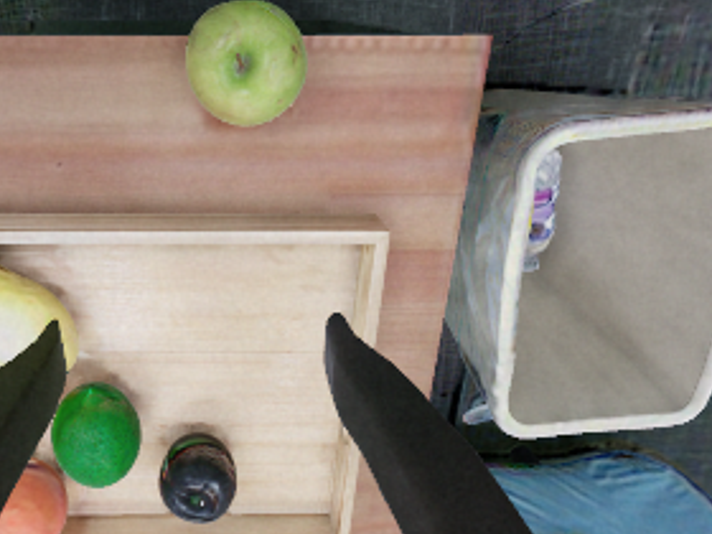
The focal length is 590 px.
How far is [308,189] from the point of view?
413 mm

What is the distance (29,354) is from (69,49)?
26.1 cm

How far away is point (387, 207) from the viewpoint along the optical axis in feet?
1.43

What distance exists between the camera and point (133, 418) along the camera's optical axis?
41.1cm

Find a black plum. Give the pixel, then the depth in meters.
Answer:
(204, 471), 0.429 meters

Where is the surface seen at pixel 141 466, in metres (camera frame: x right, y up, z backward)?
(-0.186, -0.168, -0.474)

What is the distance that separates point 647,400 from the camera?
729 millimetres

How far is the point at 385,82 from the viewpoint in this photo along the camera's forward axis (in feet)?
1.30

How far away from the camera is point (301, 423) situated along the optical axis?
0.49 meters

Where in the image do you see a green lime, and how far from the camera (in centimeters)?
[87,418], 38.3 centimeters

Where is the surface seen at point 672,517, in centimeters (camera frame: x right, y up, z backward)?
(39.4, -33.2, -95.0)

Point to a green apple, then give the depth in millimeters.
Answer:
(268, 59), 309 millimeters

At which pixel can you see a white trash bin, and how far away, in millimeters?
(550,354), 780 millimeters

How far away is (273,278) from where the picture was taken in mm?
431

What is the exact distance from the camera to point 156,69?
35.2 centimetres

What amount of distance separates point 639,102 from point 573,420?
1.049 ft

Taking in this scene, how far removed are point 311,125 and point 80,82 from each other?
15.5 cm
